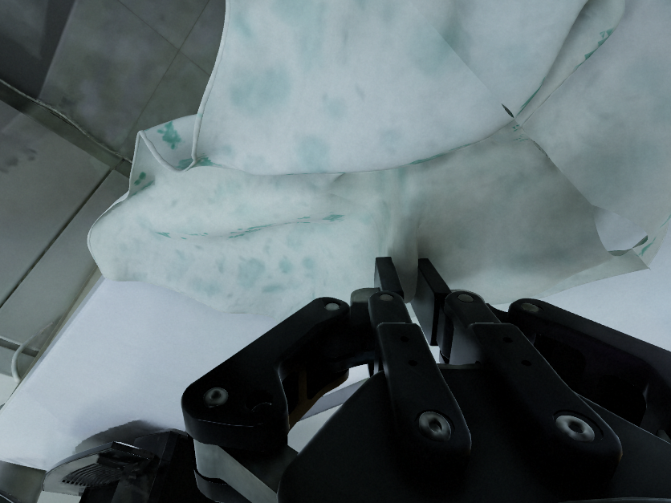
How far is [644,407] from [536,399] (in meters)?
0.05

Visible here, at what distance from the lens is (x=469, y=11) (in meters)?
0.11

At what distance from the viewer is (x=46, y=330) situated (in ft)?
2.44

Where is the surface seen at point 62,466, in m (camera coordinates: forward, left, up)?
(0.473, 0.362, -0.284)

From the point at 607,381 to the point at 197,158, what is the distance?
151 mm

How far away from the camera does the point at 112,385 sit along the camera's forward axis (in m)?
0.40

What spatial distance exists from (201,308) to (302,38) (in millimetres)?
225

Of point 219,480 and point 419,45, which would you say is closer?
point 219,480

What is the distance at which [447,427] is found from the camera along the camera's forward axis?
6.7cm

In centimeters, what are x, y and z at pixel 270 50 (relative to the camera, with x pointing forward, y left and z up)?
(13.4, 2.4, 7.4)

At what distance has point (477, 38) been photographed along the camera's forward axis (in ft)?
0.36

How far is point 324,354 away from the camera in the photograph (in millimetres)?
117

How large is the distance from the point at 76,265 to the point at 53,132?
41.9cm

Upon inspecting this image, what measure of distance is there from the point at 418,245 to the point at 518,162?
2.03 inches

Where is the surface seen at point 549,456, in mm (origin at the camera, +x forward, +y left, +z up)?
(67, -37, -36)

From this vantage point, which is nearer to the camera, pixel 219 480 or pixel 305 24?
pixel 219 480

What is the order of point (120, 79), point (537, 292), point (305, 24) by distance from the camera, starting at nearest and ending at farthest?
point (305, 24), point (537, 292), point (120, 79)

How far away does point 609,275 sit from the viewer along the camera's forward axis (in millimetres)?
211

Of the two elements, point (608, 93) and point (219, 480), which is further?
point (608, 93)

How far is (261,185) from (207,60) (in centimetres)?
95.6

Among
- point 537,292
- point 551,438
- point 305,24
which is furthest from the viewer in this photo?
point 537,292

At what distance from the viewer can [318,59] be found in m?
0.13

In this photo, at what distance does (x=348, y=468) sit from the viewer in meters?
0.07
